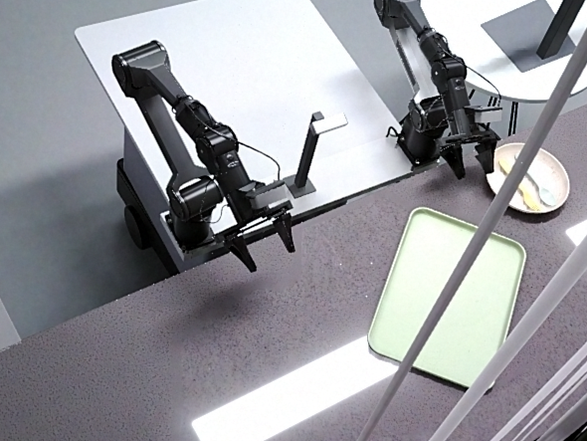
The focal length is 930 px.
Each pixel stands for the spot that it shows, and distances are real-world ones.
How far are the spot at pixel (448, 80) and the spot at pixel (218, 124) from each other? Just about 0.55 m.
Is the camera closer to the spot at pixel (514, 148) than to the spot at pixel (97, 151)? (Y/N) Y.
please estimate depth for the spot at pixel (448, 80) Close to 1.96 m.
The spot at pixel (97, 151) to the spot at pixel (348, 193), how far? Just about 1.13 m.
Say which is nearer to the lens: the spot at pixel (218, 124) or the spot at pixel (348, 193). The spot at pixel (218, 124), it seems.
How far apart, point to point, are the spot at pixel (104, 89) and the spot at pixel (217, 87)? About 0.26 m, straight-line.
depth from camera for the spot at pixel (217, 87) It's 2.24 m away.
How far does the camera sit from the spot at pixel (104, 89)? 2.18 m.
